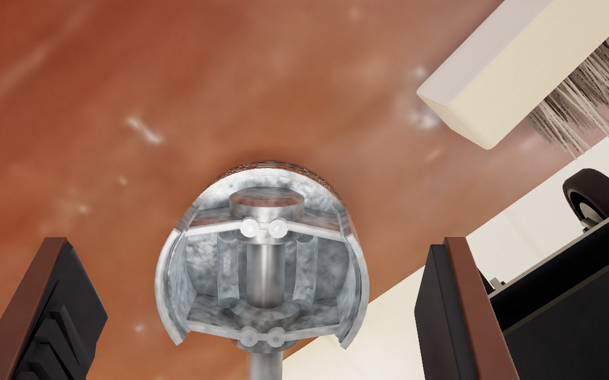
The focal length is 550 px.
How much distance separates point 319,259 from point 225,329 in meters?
0.031

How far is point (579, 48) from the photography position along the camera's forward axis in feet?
0.397

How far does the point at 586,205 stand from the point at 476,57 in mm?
916

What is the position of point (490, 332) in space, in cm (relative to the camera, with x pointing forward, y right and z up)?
(9.7, 3.3, -2.5)

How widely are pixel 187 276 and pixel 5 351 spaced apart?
0.187 feet

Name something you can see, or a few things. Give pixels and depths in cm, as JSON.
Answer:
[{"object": "silver metal piston", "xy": [292, 247], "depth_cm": 14.8}, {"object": "light wooden wire brush", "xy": [480, 81], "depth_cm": 12.2}]

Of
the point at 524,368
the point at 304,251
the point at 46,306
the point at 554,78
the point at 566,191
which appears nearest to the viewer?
the point at 46,306

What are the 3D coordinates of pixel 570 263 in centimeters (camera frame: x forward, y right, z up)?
(75.6, 36.6, -10.1)

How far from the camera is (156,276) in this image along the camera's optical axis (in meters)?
0.127

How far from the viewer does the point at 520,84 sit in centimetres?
12.2

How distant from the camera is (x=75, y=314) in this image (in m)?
0.113

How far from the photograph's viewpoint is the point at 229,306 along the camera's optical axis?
145 mm

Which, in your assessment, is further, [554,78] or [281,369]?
[281,369]

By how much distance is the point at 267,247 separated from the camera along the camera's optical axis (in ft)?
0.443

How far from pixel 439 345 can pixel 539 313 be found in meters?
0.642

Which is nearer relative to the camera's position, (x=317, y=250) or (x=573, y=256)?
(x=317, y=250)

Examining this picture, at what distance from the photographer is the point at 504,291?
30.16 inches

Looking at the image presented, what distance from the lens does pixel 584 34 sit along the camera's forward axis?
12.0 cm
